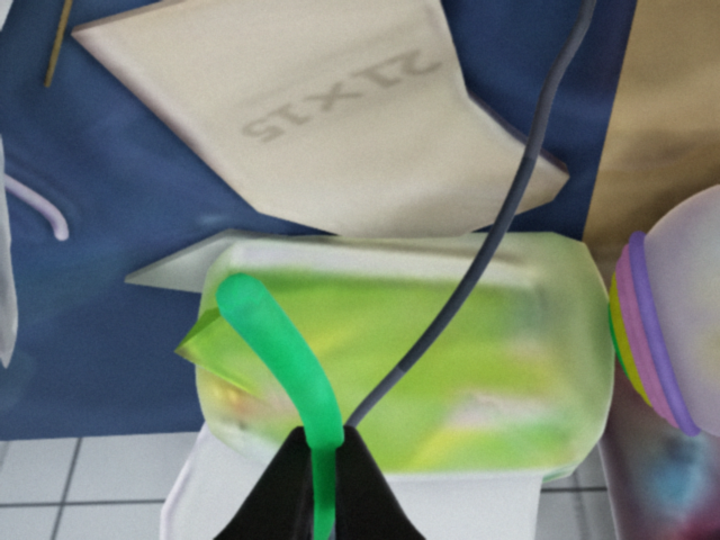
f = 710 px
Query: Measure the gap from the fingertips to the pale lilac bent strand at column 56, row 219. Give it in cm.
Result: 22.0 cm
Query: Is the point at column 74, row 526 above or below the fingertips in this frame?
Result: below
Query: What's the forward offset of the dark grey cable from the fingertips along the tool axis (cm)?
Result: 8.3 cm
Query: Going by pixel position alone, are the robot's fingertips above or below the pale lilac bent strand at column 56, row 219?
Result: below
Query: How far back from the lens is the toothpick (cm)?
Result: 23.6 cm
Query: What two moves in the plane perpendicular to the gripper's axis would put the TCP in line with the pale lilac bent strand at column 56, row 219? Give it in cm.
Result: left 11.4 cm, then down 3.8 cm
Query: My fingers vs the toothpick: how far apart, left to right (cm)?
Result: left 9.1 cm
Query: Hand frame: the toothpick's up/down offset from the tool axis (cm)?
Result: up 3.5 cm
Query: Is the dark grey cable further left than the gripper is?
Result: no
